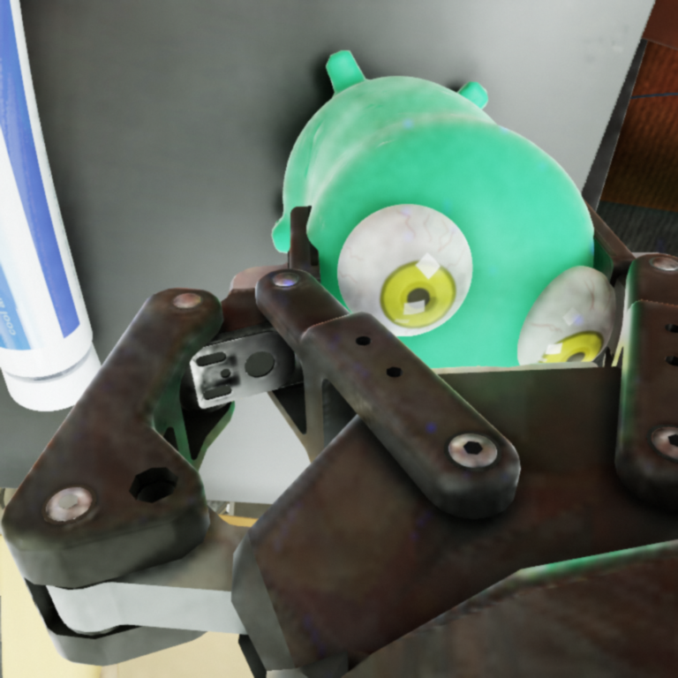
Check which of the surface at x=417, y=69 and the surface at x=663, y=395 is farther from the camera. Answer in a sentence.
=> Of the surface at x=417, y=69 and the surface at x=663, y=395, the camera is farther from the surface at x=417, y=69.
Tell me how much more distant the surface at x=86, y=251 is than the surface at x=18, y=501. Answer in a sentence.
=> Relative to the camera, the surface at x=86, y=251 is deeper than the surface at x=18, y=501 by 6.2 in.
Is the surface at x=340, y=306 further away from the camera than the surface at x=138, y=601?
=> Yes
